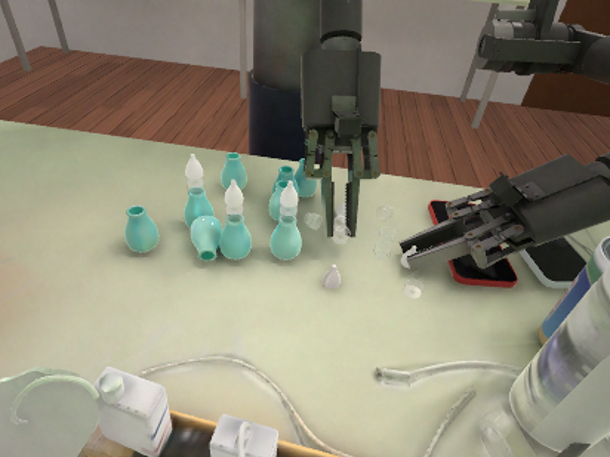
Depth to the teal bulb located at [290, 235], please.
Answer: The camera is 17.5 inches from the teal bulb located at [290, 235].
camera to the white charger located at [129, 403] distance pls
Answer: 9.4 inches from the camera.
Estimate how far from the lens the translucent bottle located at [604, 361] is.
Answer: Roughly 10.2 inches.
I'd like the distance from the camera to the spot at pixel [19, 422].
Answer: I'd say 9.5 inches.
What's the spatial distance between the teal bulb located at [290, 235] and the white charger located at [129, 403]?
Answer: Just about 9.7 inches.
